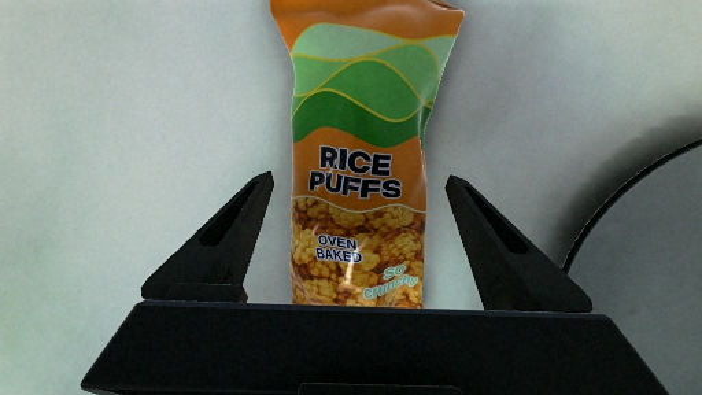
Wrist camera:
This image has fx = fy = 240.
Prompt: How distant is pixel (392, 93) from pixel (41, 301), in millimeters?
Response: 305 millimeters.

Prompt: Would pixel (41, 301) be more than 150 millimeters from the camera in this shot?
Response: Yes.

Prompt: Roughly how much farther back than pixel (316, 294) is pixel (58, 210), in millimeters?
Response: 32 millimeters.

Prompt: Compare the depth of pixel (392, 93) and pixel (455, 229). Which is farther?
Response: Pixel (455, 229).

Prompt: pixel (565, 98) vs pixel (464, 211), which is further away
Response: Pixel (565, 98).

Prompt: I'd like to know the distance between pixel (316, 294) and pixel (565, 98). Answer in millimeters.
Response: 204 millimeters.

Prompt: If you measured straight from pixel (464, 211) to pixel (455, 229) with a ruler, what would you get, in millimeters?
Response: 73 millimeters.

